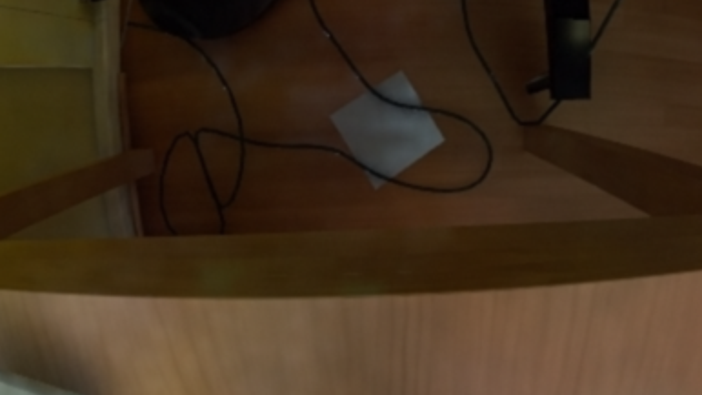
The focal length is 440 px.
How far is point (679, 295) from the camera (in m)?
0.13
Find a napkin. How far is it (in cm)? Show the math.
Pixel: (381, 148)
Edges: (363, 93), (410, 164)
Size in pixels = √((410 - 363)² + (164 - 93)²) = 85 px
Actual size ≈ 16.5 cm
Distance = focal length × actual size / size in pixels = 440 × 16.5 / 85 = 85.4 cm
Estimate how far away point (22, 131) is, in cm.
52.4
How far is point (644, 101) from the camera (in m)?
0.85
